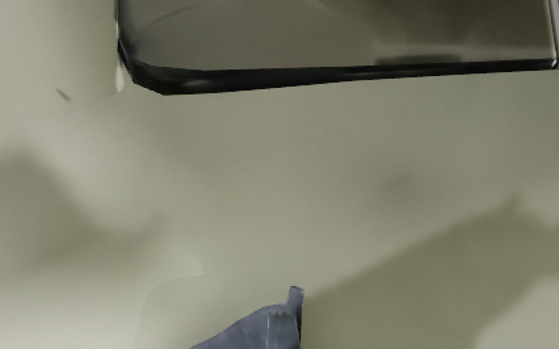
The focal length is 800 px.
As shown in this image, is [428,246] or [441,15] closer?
[428,246]

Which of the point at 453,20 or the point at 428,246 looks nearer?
the point at 428,246

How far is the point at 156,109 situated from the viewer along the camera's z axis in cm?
31.9

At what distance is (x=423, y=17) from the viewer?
334mm

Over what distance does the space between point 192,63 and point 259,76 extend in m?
0.028

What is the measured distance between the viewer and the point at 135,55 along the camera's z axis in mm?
326

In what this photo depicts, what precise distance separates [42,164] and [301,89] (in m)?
0.106

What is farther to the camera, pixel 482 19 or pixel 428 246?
pixel 482 19

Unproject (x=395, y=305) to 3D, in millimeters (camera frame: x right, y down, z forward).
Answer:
(43, 48, 292)

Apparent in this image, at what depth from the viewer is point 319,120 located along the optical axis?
0.316 m

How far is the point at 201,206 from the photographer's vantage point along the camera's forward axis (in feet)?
1.001

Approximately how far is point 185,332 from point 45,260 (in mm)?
61

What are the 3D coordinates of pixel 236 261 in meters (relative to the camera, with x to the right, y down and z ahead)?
(-0.016, 0.033, 0.298)

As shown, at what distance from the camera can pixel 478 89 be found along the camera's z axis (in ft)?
1.047

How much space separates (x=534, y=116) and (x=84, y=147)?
0.580 ft

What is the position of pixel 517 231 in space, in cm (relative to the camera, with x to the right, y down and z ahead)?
(8.9, 2.1, 30.0)

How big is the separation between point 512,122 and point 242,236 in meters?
0.114

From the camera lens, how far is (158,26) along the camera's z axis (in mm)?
330

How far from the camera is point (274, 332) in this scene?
220mm

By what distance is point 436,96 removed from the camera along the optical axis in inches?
12.54

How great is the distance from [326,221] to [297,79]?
67mm
